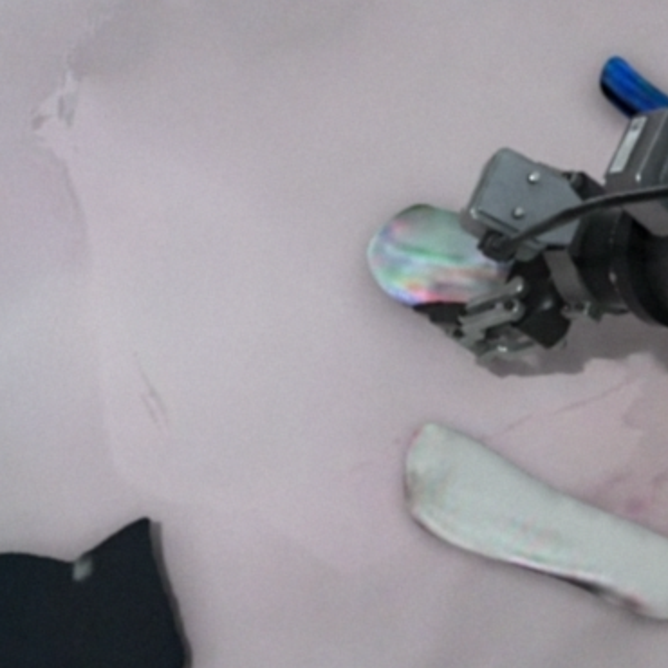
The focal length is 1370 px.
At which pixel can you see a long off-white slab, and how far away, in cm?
(529, 522), 73.8 cm

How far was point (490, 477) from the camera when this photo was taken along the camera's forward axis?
753 millimetres

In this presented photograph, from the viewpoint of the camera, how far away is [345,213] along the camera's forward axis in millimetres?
836

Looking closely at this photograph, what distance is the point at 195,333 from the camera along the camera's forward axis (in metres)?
0.813

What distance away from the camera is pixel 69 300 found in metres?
0.829

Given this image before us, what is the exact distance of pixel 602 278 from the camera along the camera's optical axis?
645 millimetres

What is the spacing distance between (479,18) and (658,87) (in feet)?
0.412

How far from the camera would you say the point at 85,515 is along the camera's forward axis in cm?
77.5

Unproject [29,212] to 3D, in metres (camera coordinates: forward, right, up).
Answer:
(0.857, -0.189, 0.076)

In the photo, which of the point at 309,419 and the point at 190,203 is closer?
the point at 309,419

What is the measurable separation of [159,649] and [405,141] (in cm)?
33.8

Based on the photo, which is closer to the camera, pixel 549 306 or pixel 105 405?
pixel 549 306

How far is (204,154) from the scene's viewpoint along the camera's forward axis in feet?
2.827

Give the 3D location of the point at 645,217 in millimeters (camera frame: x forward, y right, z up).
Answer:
(574, 133, 49)

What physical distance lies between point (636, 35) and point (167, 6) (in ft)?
1.025

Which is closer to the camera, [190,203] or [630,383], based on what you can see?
[630,383]

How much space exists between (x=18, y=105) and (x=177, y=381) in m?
0.229

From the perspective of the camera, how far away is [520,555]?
730 millimetres
